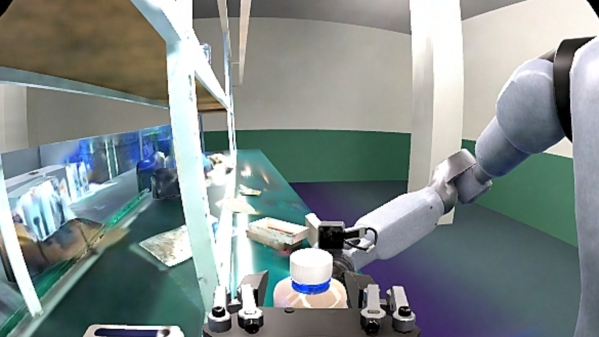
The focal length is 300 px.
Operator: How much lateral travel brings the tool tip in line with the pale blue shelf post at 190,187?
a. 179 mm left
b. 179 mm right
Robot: a
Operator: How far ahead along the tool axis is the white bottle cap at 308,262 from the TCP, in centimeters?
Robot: 1.1 cm
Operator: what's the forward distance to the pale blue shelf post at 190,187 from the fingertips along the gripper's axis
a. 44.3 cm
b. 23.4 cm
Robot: b
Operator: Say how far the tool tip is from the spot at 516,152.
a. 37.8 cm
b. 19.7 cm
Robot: a
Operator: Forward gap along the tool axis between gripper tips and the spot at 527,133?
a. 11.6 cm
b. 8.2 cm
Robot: b
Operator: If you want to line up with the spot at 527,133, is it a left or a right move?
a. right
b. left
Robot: a
